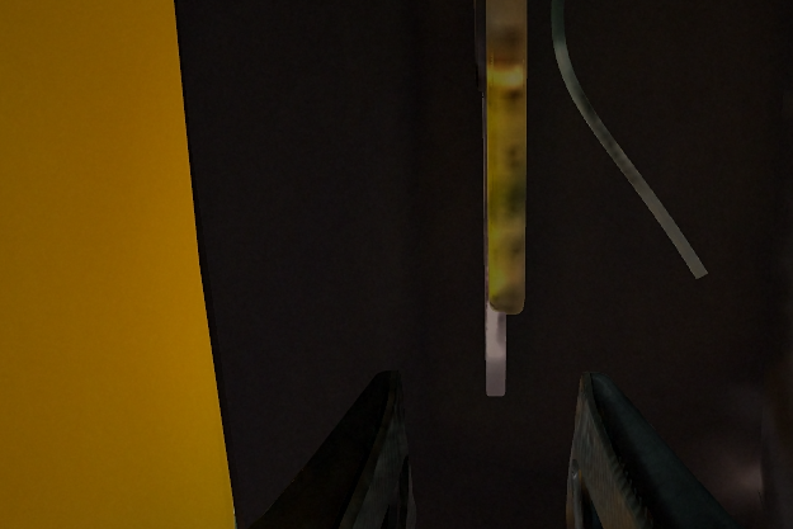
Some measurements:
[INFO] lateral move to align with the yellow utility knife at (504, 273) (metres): right by 0.009
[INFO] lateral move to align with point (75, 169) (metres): left by 0.076
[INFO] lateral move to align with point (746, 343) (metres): right by 0.098
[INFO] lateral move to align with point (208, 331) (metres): left by 0.075
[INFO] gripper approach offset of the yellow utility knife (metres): 0.113
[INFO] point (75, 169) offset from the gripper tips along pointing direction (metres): 0.038
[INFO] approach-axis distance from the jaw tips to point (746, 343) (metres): 0.104
